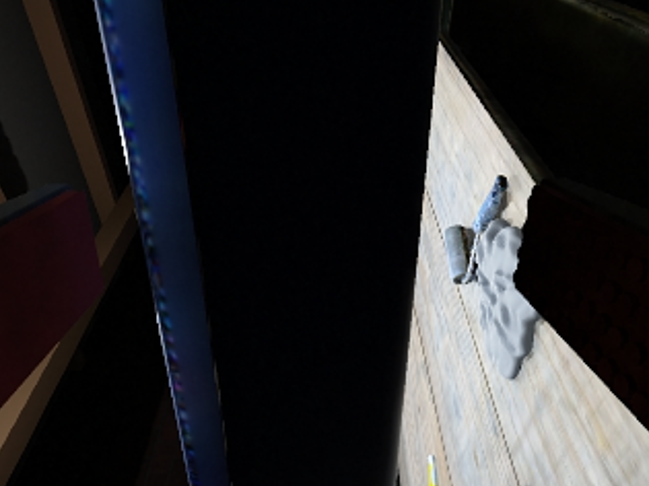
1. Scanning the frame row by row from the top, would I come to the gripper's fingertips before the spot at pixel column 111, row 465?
Yes
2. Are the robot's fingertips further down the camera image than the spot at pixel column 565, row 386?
No
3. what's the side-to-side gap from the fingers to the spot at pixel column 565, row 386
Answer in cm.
Right: 24.7 centimeters
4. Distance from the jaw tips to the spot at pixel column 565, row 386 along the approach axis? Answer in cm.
About 26.7 centimeters
